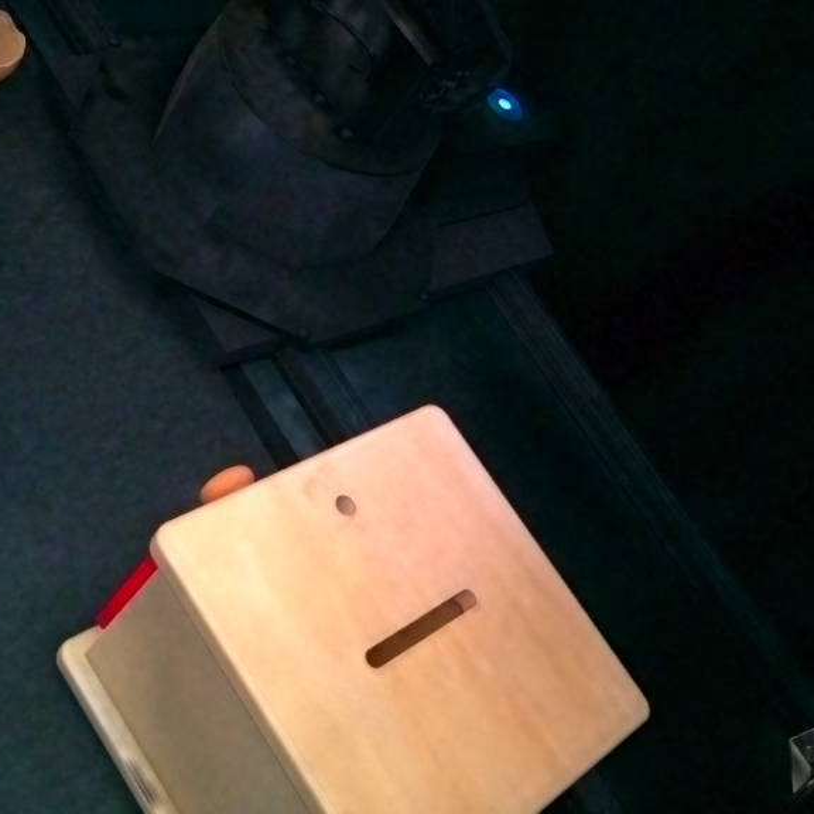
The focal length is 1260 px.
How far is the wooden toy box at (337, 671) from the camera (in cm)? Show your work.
Real span: about 18.4 cm
Edge pixels: (141, 809), (532, 535)
Apparent span = sqrt((532 - 141)^2 + (809 - 535)^2) = 477 px
Distance from the camera = focal length * real span / apparent span = 1260 * 18.4 / 477 = 48.6 cm
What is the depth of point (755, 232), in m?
0.64
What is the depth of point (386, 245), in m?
0.68
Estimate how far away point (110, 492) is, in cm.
55.3
